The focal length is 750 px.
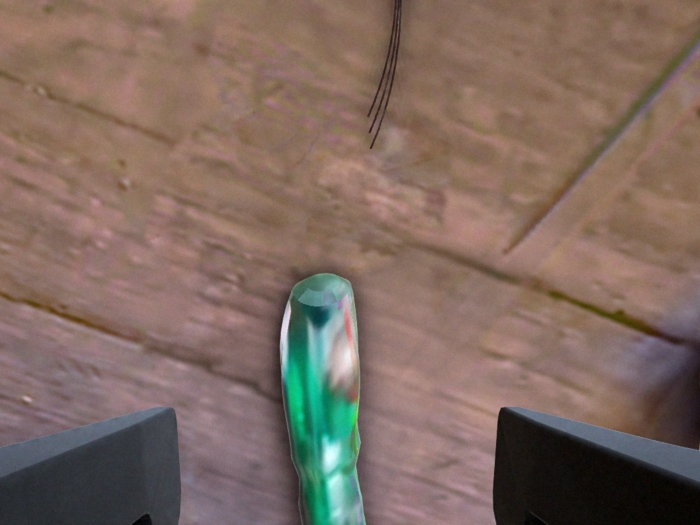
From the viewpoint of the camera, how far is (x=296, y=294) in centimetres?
18.1

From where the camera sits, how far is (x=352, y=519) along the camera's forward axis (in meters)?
0.19

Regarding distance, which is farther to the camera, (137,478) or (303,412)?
(303,412)

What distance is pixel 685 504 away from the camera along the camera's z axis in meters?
0.05

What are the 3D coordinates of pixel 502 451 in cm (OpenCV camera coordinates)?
(1.9, 2.3, 9.1)

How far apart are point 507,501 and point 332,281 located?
0.324 ft

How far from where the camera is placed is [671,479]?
0.05m

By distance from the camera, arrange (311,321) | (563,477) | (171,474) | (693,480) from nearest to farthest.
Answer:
1. (693,480)
2. (563,477)
3. (171,474)
4. (311,321)

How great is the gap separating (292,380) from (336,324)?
18 millimetres

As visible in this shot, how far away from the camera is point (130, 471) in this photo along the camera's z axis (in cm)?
7.2

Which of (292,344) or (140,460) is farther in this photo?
(292,344)

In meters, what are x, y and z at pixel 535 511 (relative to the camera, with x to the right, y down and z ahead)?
(0.019, 0.026, 0.077)

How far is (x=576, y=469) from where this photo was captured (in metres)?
0.07

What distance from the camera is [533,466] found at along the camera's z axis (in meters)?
0.08

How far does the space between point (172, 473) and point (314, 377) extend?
90mm

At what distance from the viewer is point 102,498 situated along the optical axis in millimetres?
64
